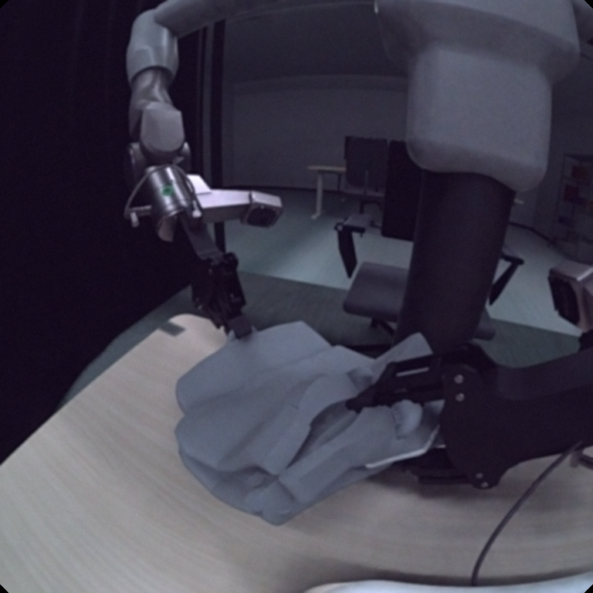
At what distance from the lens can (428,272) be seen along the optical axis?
0.34 m

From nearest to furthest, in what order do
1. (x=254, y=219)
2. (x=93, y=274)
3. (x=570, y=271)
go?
(x=570, y=271) → (x=254, y=219) → (x=93, y=274)

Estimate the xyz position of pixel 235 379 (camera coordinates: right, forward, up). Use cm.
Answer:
(-5.4, 24.2, -7.4)

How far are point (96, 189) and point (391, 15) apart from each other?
1.33 m

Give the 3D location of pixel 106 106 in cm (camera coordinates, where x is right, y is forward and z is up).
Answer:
(-87.9, 90.0, 87.5)

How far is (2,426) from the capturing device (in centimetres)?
55.0

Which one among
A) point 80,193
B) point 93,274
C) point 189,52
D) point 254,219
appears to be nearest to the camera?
point 254,219

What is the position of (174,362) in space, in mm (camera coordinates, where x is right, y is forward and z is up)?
(-146, 312, -79)

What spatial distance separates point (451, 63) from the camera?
19.5 centimetres

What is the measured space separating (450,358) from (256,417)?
0.430 feet

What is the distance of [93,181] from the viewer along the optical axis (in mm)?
990

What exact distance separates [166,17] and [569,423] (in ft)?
2.13

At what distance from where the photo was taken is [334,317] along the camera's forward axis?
159.0 cm

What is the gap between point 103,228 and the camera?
3.647 feet

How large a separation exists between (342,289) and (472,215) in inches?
64.34

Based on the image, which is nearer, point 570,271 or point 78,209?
point 570,271

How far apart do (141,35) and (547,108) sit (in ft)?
1.90

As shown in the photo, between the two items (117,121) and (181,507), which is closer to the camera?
(181,507)

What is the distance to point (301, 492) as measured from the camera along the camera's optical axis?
0.10 m

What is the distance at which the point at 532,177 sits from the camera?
0.720ft

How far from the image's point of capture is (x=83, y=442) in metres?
0.19

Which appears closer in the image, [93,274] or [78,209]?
[78,209]

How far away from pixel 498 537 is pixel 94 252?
154.0cm
